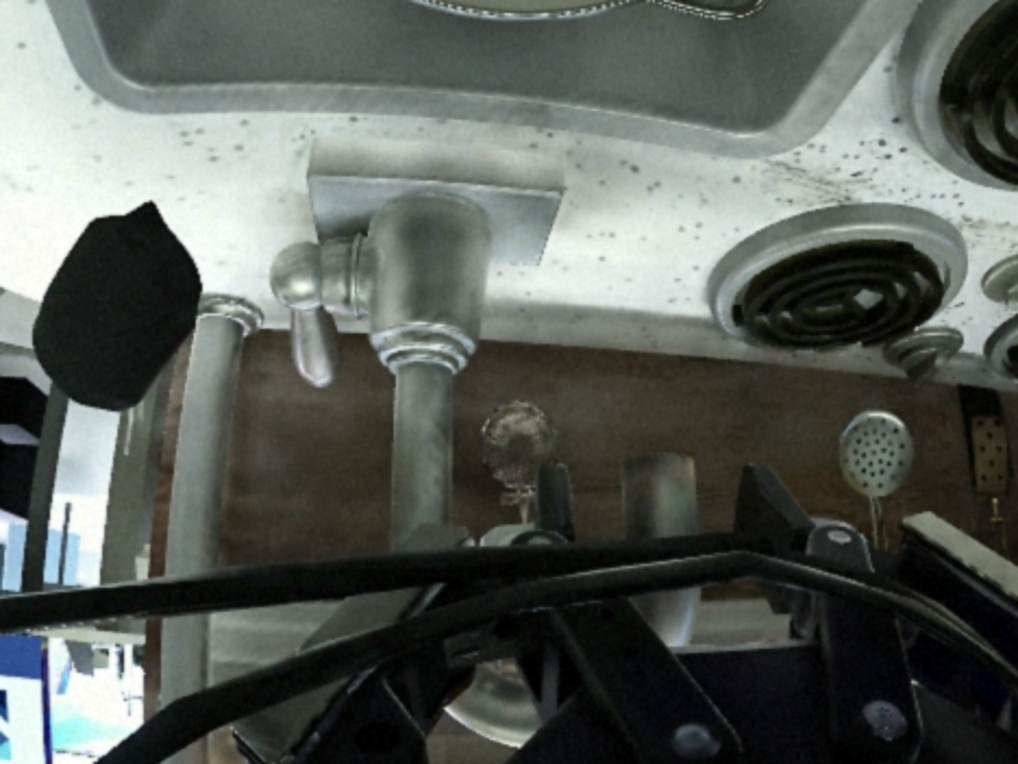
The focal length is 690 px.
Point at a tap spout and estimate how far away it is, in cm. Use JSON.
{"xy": [416, 456], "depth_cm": 21.2}
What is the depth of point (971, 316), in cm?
34.5
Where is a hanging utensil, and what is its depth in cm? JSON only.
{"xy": [875, 423], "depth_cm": 34.1}
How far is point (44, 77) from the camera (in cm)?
16.6
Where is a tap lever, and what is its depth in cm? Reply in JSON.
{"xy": [303, 284], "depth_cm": 22.2}
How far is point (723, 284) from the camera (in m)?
0.305
